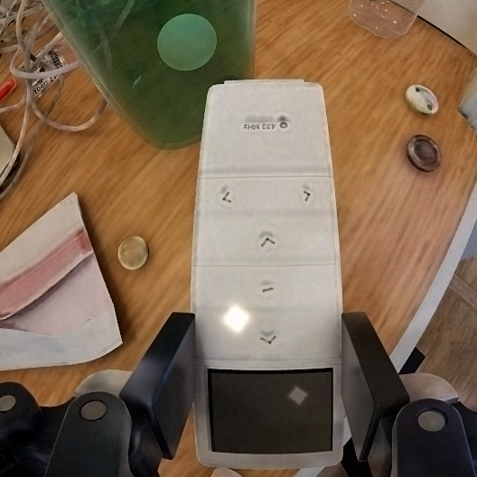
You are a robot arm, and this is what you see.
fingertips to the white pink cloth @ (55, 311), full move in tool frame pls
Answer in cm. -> 13.1 left, then 3.0 down, then 5.0 forward
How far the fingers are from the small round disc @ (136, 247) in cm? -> 10.8
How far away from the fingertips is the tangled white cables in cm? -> 17.9
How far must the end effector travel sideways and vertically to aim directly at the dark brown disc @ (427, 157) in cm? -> 10.4 right, then 5.7 up
